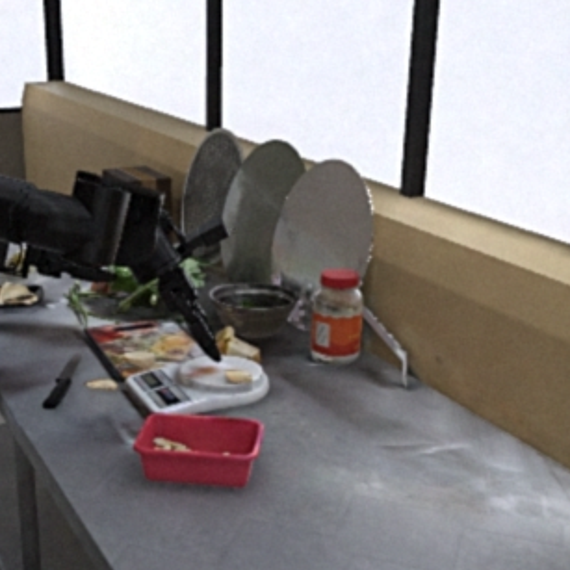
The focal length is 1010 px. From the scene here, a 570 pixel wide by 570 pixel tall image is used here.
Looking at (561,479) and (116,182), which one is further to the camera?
(561,479)

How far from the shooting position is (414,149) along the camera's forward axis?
2136 millimetres

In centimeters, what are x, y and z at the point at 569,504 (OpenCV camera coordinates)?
(40.5, 31.7, 149.3)

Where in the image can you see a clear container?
(336,312)

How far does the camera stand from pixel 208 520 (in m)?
1.400

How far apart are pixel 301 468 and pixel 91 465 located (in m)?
0.327

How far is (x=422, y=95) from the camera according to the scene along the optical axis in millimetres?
2109

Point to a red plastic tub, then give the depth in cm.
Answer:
[247,440], 158.4 cm

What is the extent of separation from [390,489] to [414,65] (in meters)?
0.946

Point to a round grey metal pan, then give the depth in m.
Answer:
(253, 199), 2.434 m

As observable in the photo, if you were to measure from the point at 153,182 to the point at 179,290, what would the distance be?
3.597ft

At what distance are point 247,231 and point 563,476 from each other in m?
1.084

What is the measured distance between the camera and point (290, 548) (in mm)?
1340

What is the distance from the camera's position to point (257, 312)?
2063 mm

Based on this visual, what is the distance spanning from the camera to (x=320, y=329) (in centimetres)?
196.8

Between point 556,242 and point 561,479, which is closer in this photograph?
point 561,479

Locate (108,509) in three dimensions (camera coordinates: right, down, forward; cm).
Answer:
(-25.3, 32.3, 141.7)

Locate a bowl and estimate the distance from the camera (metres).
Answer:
[234, 294], 2.218 metres

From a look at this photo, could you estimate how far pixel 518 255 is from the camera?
1747mm

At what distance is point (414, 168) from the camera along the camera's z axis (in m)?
2.149
